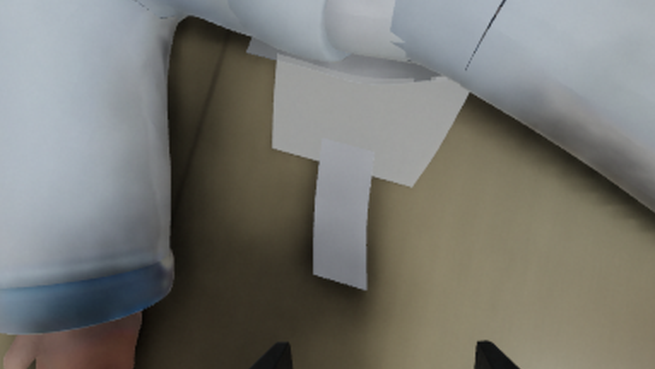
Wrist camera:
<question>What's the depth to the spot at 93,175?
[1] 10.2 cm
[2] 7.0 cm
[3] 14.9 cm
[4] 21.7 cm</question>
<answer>3</answer>
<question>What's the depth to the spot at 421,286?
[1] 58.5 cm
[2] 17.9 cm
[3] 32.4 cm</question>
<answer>2</answer>
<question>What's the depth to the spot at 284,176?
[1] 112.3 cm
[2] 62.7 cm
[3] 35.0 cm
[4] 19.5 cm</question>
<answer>4</answer>
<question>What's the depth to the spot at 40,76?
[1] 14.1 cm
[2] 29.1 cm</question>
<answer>1</answer>
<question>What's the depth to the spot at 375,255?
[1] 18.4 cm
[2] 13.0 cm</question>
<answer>1</answer>
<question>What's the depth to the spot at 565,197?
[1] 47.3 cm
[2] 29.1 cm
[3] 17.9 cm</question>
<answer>3</answer>
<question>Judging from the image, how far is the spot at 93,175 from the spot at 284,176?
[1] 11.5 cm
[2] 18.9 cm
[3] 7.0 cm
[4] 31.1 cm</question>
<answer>3</answer>
